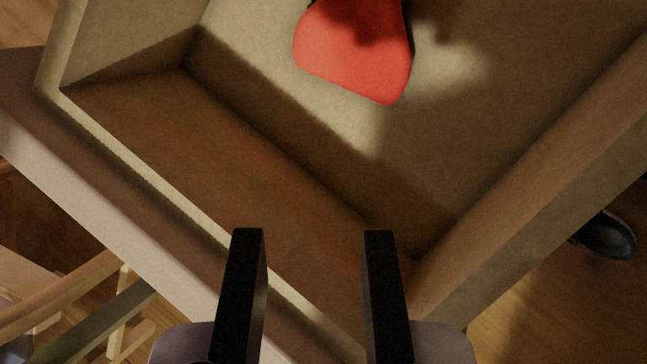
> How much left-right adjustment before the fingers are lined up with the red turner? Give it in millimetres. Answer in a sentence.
The lateral shift required before the jaws line up with the red turner is 13mm to the right.
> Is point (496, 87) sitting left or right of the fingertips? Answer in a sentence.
To reach point (496, 87), the hand has to go right.
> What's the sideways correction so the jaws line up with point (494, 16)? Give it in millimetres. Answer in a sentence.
In the left-right direction, point (494, 16) is displaced from the claw by 70mm to the right.
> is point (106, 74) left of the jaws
Yes.
